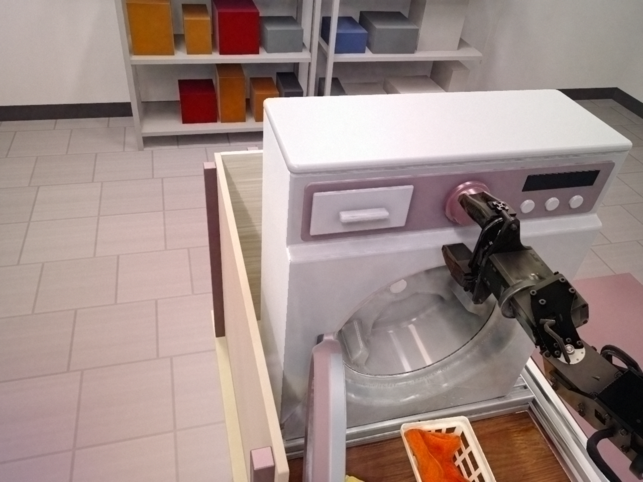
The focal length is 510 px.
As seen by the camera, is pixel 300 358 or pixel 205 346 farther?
pixel 205 346

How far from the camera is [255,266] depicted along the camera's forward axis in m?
1.01

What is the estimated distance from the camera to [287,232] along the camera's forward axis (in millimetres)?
503

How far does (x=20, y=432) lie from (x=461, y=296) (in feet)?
5.11

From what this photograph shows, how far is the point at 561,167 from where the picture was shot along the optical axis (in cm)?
53.8

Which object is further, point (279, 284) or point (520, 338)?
point (520, 338)

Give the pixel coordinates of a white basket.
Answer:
(487, 471)

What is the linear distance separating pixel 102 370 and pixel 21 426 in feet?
0.95

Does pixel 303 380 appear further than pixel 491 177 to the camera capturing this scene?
Yes

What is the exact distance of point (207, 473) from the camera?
62.25 inches

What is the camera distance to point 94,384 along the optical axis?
1.79 meters

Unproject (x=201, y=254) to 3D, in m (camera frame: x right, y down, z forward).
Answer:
(-0.548, 0.063, 2.345)

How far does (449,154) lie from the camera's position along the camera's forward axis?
49.3 cm

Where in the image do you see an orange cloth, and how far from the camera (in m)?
[442,453], 0.740 m

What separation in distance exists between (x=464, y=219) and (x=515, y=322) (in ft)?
0.79

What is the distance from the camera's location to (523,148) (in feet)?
1.69

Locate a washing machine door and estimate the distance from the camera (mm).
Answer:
(322, 392), 444 mm

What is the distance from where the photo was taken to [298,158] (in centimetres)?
46.3

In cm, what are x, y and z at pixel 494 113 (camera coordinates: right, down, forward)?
(19.3, -14.3, 57.5)

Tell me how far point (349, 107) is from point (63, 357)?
5.642 feet

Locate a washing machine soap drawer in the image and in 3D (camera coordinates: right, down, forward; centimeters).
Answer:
(328, 211), at (0.7, -2.8, 48.8)
